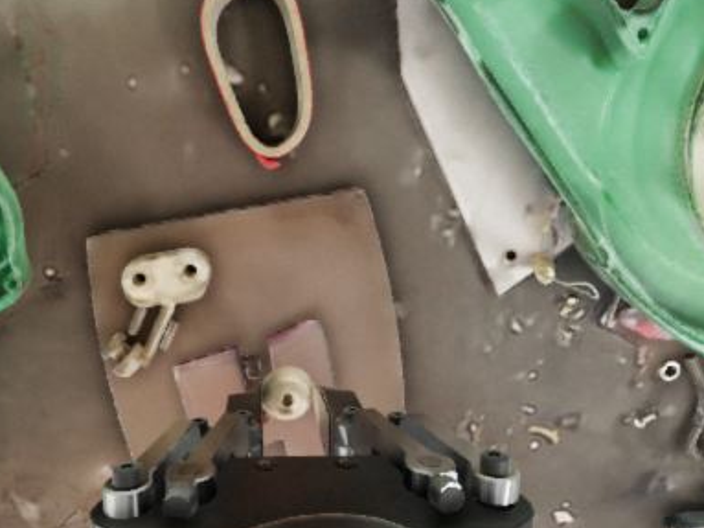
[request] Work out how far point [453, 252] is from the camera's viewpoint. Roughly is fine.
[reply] roughly 28 centimetres
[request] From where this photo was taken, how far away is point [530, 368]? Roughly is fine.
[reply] roughly 30 centimetres
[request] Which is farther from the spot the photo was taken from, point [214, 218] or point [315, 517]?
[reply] point [214, 218]
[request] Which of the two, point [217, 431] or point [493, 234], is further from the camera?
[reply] point [493, 234]
